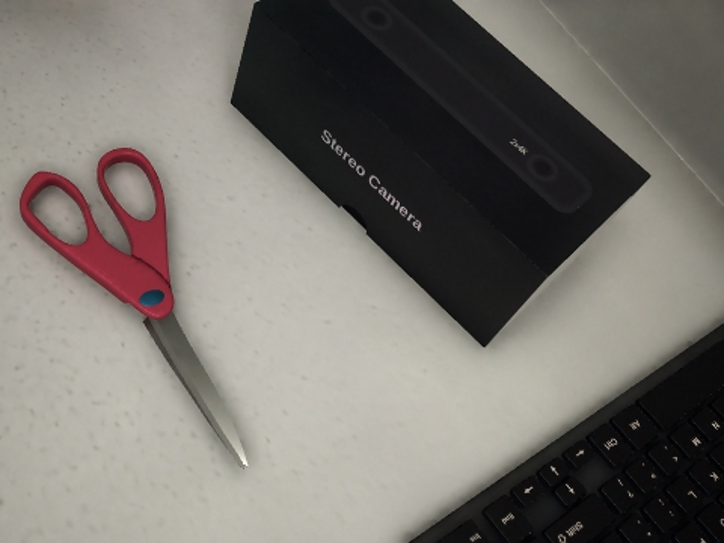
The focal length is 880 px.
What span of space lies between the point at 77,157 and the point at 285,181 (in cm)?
10.9

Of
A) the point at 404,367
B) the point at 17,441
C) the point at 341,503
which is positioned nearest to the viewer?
the point at 17,441

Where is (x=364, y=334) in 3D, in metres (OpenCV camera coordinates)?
(0.001, 0.032, 0.453)

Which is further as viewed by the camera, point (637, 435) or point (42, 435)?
point (637, 435)

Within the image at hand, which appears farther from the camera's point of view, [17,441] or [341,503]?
[341,503]

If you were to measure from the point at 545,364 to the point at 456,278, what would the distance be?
0.237ft

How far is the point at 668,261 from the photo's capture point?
1.776ft

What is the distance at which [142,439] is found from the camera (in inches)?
15.47

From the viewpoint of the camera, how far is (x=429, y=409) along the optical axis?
1.447ft

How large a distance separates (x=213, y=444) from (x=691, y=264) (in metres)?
0.32

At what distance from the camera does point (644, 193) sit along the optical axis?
566 mm

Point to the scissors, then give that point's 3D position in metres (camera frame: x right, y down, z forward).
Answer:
(142, 278), at (-0.104, 0.003, 0.424)

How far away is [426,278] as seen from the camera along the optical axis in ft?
1.54

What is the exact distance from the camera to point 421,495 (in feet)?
1.37

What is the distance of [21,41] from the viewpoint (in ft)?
1.60

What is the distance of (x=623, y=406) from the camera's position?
46.6cm

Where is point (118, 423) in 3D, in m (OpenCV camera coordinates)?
(-0.108, 0.067, 0.394)

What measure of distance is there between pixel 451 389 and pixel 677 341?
151 millimetres
